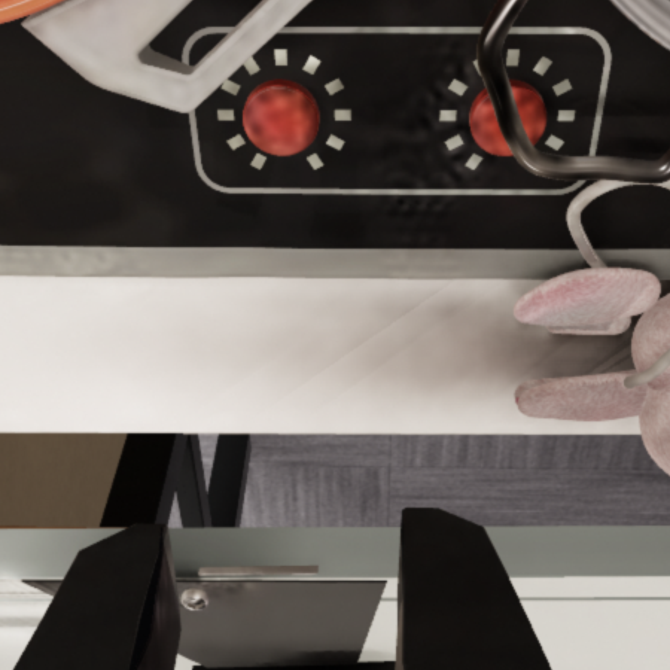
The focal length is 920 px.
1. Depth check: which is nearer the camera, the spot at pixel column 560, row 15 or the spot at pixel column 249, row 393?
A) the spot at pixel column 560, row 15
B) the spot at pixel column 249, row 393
A)
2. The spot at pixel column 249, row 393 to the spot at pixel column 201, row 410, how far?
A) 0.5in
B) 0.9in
A)
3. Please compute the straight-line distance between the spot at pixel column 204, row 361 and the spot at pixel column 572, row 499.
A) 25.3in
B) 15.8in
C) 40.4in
C)
